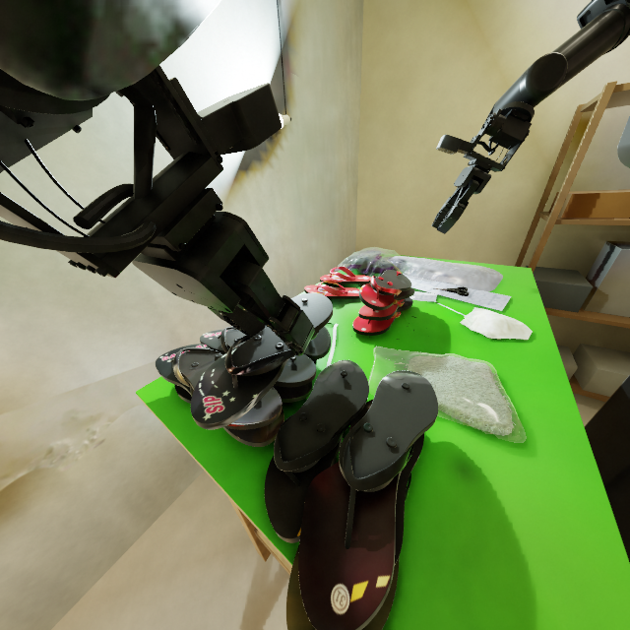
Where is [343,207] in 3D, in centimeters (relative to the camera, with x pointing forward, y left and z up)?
(160.7, -20.2, 77.7)

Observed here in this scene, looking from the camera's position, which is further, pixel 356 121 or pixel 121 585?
pixel 356 121

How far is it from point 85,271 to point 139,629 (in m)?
1.086

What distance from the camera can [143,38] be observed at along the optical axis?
0.173ft

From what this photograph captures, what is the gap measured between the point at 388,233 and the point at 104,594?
2268 millimetres

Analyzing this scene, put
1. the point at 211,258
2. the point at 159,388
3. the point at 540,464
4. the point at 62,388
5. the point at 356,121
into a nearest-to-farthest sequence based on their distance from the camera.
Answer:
the point at 211,258 < the point at 540,464 < the point at 159,388 < the point at 62,388 < the point at 356,121

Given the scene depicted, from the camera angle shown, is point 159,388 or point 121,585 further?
point 121,585

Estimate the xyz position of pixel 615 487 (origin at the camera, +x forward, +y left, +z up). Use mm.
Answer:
(367, -496, -285)

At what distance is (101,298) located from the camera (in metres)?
0.616

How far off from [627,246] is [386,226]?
46.73 inches

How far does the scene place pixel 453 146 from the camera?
0.564m

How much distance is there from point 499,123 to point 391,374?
26.29 inches

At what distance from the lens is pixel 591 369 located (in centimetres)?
120.7

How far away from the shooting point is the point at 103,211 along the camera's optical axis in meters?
0.113

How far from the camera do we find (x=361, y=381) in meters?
0.327

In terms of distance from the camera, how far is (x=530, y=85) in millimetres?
491

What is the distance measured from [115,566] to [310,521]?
3.948 ft

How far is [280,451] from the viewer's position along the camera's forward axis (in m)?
0.234

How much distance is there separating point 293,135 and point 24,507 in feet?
5.197

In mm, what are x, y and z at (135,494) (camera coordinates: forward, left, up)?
(819, 660, -660)

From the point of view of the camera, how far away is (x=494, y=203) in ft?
4.409

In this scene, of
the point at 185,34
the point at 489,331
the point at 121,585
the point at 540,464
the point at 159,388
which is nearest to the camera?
the point at 185,34

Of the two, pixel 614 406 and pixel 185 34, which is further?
pixel 614 406
